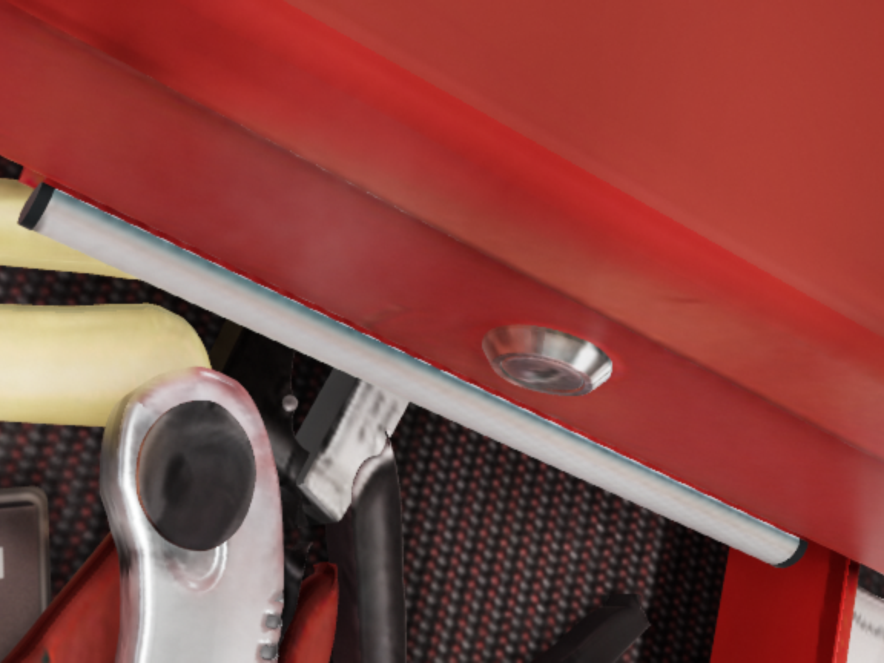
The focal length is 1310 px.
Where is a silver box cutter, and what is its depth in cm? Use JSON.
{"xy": [221, 564], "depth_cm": 25.3}
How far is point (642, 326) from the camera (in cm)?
19.1
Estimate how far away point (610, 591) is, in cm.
34.0
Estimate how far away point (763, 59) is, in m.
0.175
